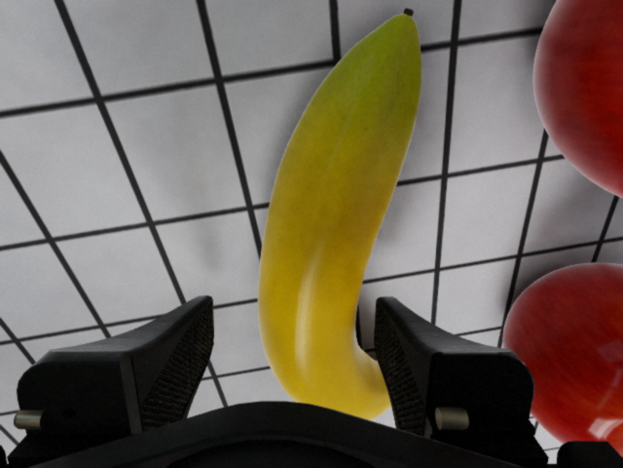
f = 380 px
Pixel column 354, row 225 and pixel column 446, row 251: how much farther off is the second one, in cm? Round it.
6 centimetres

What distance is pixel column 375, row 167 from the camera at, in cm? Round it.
11 centimetres

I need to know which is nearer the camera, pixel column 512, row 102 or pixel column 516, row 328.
pixel column 512, row 102

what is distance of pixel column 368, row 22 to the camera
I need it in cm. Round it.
12 centimetres

